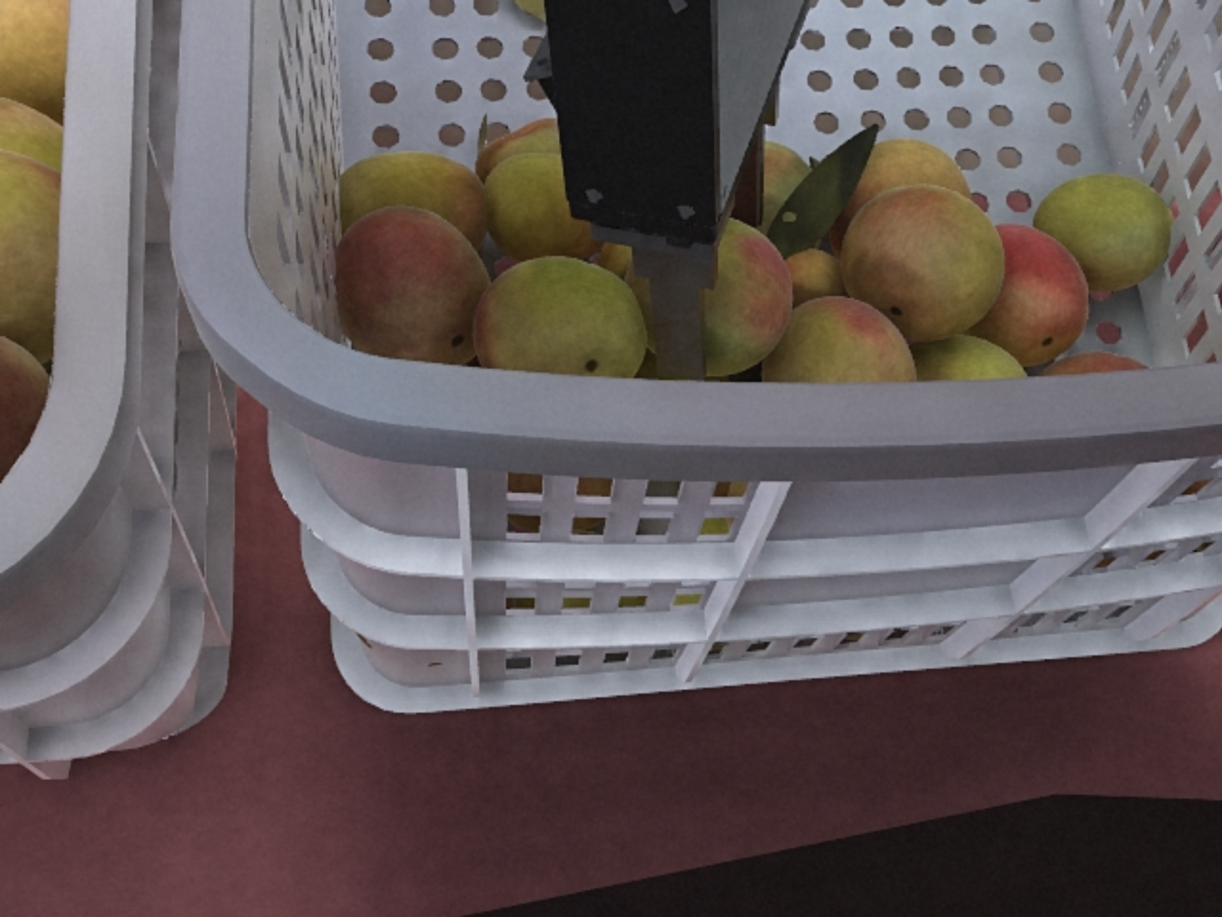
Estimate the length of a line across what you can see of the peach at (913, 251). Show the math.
Actual size ≈ 5.9 cm
Endpoints: (859, 210), (990, 309)
Size in the image = √((990 - 859)² + (309 - 210)²) = 164 px
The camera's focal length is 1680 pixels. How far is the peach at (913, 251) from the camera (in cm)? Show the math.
Distance from the camera = focal length × actual size / size in the image = 1680 × 5.9 / 164 = 60.4 cm
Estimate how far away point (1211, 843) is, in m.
0.562
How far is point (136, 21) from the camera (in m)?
0.391
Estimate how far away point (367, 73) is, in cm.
69.2
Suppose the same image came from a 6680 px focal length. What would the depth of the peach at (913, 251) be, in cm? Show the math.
Distance from the camera = focal length × actual size / size in the image = 6680 × 5.9 / 164 = 240.3 cm
